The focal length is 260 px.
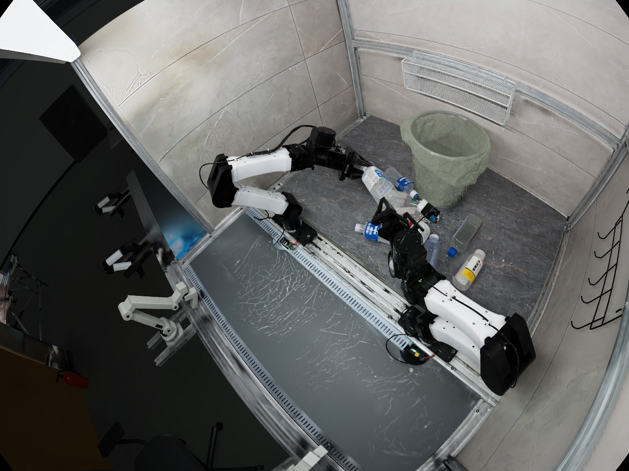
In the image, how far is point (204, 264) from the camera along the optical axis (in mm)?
1022

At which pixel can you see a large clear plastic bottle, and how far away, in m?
(372, 173), 0.752 m

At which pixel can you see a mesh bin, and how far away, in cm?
(414, 180), 91.6 cm

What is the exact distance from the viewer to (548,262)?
685mm

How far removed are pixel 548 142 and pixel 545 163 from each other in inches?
3.99

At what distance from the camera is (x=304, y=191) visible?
111.2cm

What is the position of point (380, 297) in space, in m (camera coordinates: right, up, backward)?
(0.209, -0.197, -0.808)

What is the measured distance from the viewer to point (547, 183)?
0.768 m

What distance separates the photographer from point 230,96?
2.772 ft

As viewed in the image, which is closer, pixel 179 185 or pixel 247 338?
pixel 247 338

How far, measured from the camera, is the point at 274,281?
2.980 feet

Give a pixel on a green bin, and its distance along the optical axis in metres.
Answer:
[426, 137], 0.862 metres

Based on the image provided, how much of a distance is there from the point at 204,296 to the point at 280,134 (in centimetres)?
76.0

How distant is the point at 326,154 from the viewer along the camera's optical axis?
2.571 ft

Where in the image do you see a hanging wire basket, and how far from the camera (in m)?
[406,86], 0.909 m

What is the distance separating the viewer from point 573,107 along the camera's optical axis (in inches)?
19.25

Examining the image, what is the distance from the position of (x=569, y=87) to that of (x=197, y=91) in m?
1.244

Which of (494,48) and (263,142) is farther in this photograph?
(263,142)

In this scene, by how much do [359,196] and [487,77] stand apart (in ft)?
2.254

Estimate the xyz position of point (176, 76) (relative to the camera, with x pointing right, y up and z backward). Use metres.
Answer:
(-0.445, 0.515, -0.662)
